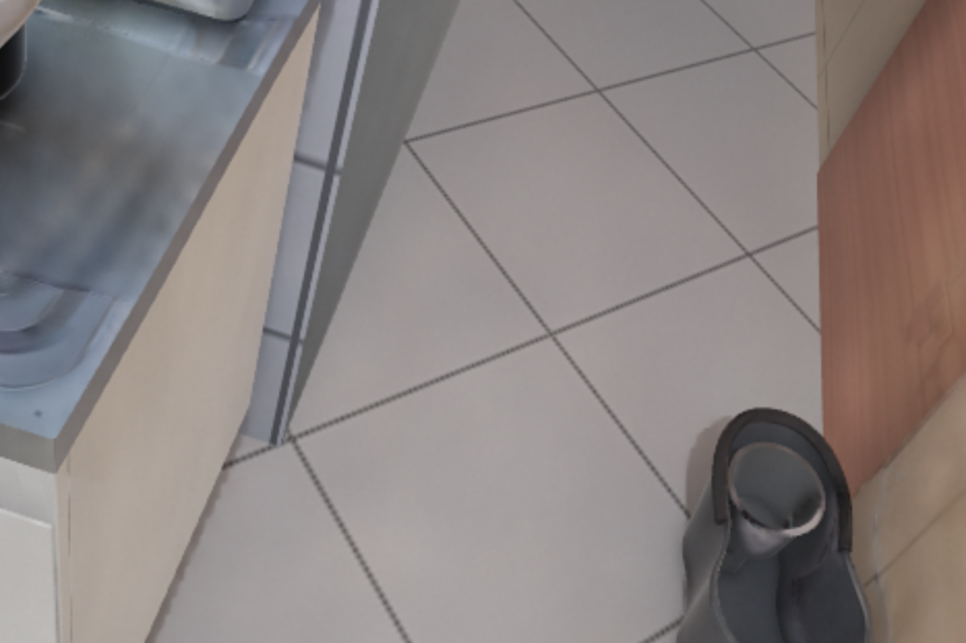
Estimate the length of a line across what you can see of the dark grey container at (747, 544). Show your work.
True size ≈ 23.4 cm
Edges: (683, 548), (852, 548)
Size in pixels = 852 − 683 = 169 px
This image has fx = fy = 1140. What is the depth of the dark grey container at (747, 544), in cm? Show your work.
Depth = focal length × true size ÷ size in pixels = 1140 × 23.4 ÷ 169 = 157.8 cm
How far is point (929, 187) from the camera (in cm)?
170.8
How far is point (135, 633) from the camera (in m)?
1.145
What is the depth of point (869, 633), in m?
1.367
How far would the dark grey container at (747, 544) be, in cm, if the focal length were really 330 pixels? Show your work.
Depth = focal length × true size ÷ size in pixels = 330 × 23.4 ÷ 169 = 45.7 cm
